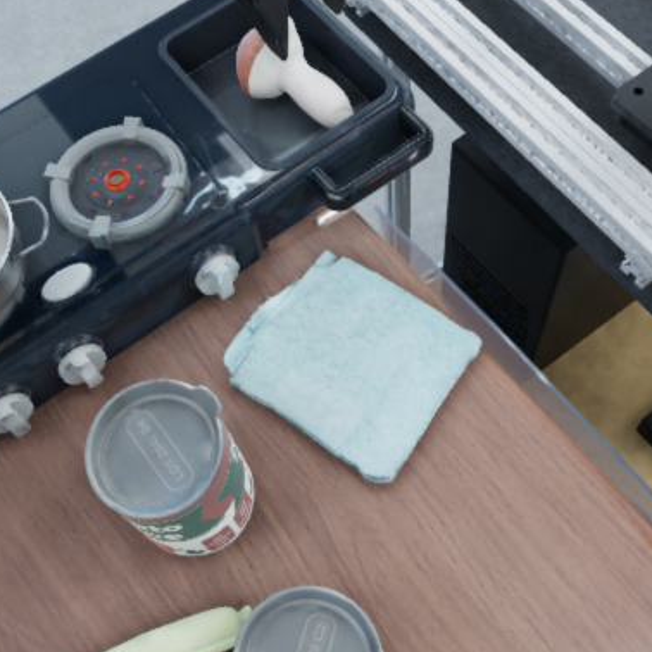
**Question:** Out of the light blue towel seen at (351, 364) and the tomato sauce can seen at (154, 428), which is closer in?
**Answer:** The nearer one is the tomato sauce can.

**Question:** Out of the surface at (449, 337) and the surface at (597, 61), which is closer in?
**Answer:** The nearer one is the surface at (449, 337).

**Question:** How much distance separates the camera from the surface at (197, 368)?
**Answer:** Maybe 0.503 m.

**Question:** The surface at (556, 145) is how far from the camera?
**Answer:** Looks like 0.555 m.

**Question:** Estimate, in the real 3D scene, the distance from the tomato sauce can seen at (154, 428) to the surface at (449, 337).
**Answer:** That's roughly 0.177 m.

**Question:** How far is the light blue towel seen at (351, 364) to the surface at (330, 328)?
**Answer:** Estimated: 0.026 m.

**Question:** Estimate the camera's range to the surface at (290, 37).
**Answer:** 0.538 m.

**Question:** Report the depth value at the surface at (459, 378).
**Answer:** Close to 0.485 m.

